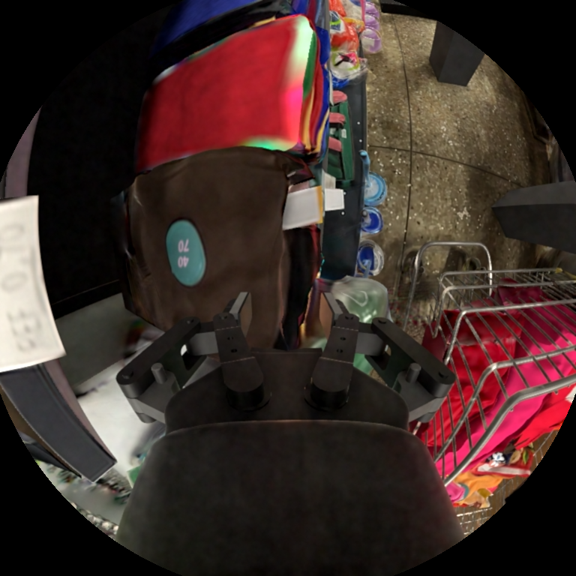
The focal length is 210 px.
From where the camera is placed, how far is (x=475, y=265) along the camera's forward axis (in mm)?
537

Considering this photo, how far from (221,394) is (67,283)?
45.6 centimetres

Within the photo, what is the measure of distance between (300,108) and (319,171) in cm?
12.6

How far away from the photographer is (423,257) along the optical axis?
0.687m

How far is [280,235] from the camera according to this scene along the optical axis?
0.535ft

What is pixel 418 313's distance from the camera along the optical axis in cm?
75.2

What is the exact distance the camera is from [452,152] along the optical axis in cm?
50.9

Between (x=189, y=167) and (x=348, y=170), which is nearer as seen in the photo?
(x=189, y=167)

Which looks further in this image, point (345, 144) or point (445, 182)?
point (445, 182)

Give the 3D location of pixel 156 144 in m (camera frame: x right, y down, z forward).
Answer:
(-0.210, -0.229, 0.236)

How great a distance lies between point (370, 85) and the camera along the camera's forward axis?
531mm

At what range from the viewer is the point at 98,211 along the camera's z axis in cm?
29.0

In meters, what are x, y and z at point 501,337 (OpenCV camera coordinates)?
(0.248, 0.058, 0.151)

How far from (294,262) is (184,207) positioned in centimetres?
12.8

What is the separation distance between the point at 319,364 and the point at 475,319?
0.810 ft

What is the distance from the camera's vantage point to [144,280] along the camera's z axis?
258 mm

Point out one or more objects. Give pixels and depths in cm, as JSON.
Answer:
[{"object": "wire shopping cart", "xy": [474, 267], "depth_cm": 54.1}]

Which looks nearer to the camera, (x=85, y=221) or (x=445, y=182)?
(x=85, y=221)
